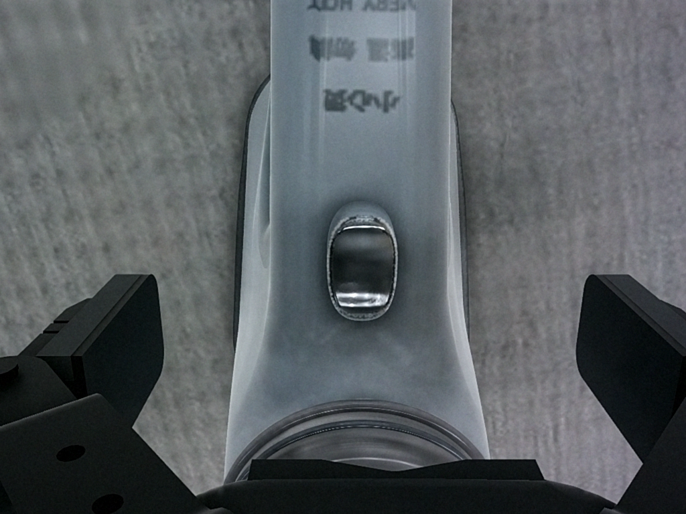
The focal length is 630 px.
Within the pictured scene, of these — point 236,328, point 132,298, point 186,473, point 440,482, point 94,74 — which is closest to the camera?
point 440,482

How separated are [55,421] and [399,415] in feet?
0.222

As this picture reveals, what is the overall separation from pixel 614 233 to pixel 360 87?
0.423 ft

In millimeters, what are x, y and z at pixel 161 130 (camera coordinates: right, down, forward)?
(-55, -38, 189)

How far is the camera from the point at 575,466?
0.750ft

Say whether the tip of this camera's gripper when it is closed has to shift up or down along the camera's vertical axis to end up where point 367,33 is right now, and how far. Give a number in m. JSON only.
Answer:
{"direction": "up", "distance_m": 0.046}

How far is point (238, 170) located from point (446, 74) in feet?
0.324

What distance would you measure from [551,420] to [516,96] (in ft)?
0.372

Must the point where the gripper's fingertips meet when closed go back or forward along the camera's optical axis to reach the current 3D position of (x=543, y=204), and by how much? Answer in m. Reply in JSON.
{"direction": "forward", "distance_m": 0.063}

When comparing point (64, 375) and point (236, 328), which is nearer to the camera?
point (64, 375)

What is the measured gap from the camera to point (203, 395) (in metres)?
0.219

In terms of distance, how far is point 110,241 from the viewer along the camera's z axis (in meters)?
0.200

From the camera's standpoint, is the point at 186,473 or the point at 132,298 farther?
the point at 186,473

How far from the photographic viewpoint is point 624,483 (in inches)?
9.09

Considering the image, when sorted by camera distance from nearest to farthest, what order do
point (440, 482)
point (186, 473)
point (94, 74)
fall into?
point (440, 482) → point (94, 74) → point (186, 473)

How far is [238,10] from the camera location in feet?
0.584

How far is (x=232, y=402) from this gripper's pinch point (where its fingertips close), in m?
0.043

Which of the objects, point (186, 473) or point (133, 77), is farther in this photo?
point (186, 473)

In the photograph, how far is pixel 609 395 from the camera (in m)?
0.114

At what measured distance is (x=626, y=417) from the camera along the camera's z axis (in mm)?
107

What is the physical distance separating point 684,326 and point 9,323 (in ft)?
0.651

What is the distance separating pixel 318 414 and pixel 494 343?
111 mm

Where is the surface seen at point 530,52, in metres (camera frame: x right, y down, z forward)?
(0.054, -0.059, 0.182)

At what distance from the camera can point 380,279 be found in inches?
4.23

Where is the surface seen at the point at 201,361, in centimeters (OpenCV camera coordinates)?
(-4.8, 3.6, 21.5)

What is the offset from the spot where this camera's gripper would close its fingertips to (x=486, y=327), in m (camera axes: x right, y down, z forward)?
(0.042, 0.013, 0.077)

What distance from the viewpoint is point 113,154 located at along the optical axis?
0.191m
